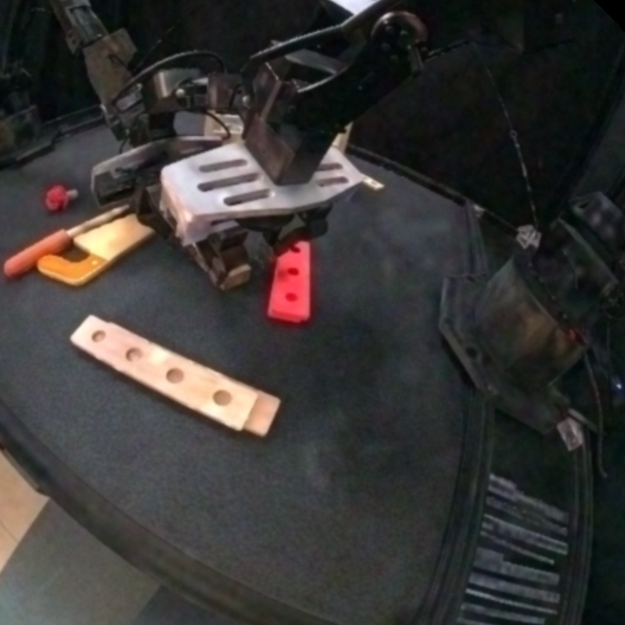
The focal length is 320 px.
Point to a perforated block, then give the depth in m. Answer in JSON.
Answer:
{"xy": [302, 267], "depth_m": 0.308}

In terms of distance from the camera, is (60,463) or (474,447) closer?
(60,463)

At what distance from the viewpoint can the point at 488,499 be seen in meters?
0.201

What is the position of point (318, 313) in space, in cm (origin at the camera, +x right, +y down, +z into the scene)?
(0.6, 0.1, 28.8)

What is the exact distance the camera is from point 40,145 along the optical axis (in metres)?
0.398

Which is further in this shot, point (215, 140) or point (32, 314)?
point (215, 140)

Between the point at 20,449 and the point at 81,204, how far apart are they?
0.321 metres

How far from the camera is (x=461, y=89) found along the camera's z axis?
0.491 metres

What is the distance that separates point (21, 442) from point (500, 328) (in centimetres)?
40.4

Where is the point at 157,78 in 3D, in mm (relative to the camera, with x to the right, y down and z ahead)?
(-115, -191, 186)

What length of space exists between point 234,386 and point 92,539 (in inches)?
34.03

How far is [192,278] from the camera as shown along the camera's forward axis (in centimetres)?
27.8

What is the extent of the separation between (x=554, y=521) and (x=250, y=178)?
386mm

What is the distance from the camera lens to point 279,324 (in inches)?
10.52

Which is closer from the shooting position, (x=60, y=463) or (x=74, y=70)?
(x=60, y=463)

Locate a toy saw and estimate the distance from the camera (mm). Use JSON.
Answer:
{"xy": [103, 239], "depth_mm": 276}

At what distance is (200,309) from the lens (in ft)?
0.842

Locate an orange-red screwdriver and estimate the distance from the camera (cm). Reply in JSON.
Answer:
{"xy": [20, 261], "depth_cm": 21.7}

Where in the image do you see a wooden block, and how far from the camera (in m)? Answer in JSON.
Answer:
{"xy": [189, 393], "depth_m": 0.192}

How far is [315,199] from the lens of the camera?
19.5 cm

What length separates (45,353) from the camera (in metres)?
0.186
